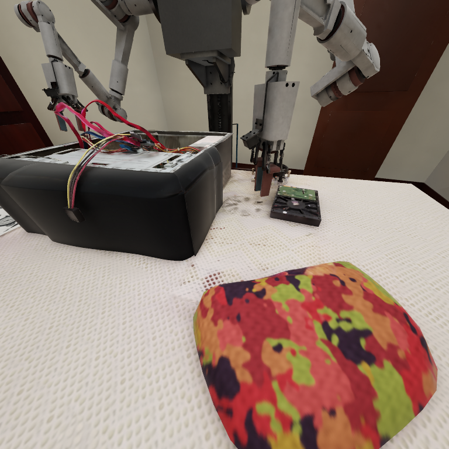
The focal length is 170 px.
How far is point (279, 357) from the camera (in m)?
0.130
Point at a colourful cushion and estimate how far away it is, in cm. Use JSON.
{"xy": [307, 358], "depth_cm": 13.1}
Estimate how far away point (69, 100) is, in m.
0.559
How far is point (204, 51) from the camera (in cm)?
62.3
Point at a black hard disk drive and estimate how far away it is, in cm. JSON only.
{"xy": [296, 201], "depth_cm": 38.7}
